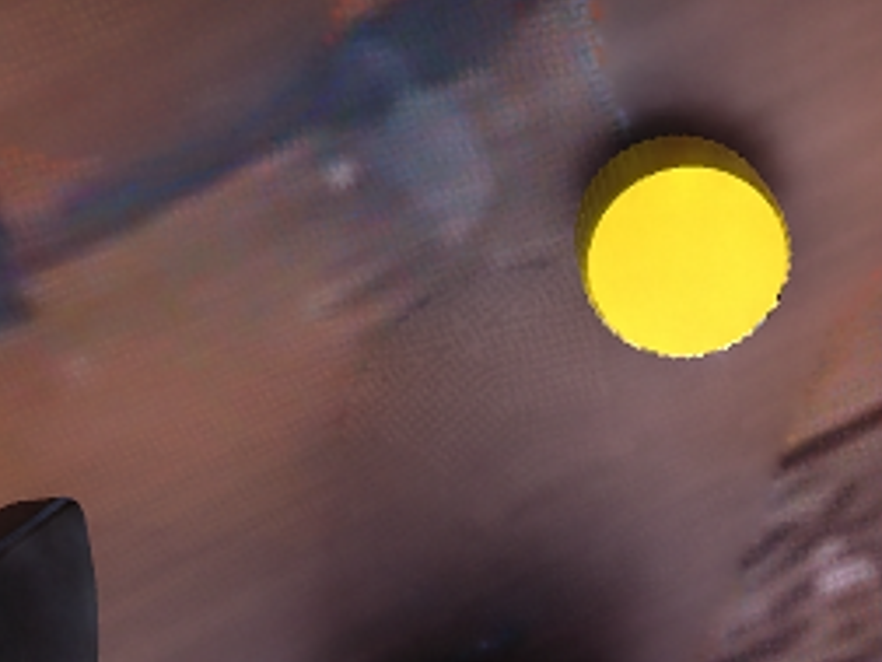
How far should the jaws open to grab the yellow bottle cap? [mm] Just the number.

31

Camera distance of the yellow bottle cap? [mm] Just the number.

214

